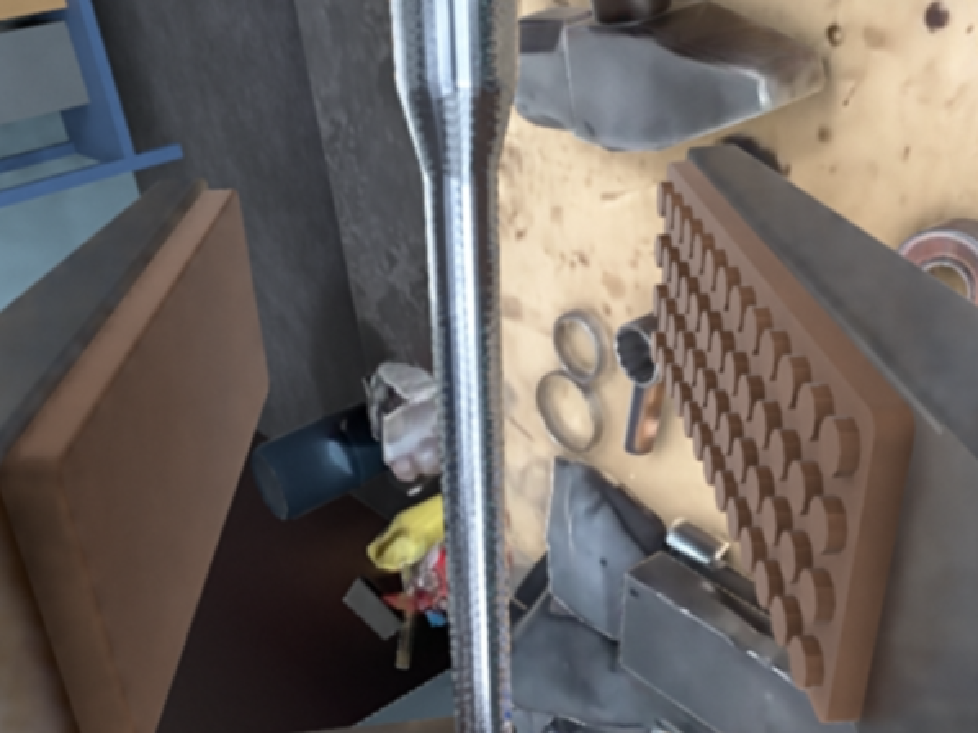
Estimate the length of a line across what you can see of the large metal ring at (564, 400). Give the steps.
Physical size ≈ 4.5 cm
Edges: (550, 371), (589, 449)
Apparent size = √((589 − 550)² + (449 − 371)²) = 87 px
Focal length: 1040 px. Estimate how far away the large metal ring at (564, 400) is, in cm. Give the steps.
Distance = focal length × physical size ÷ apparent size = 1040 × 4.5 ÷ 87 = 53.8 cm
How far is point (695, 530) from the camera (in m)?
0.489
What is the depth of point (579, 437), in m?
0.548
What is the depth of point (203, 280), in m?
0.081
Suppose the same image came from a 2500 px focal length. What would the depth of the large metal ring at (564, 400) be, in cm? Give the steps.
Distance = focal length × physical size ÷ apparent size = 2500 × 4.5 ÷ 87 = 129.3 cm
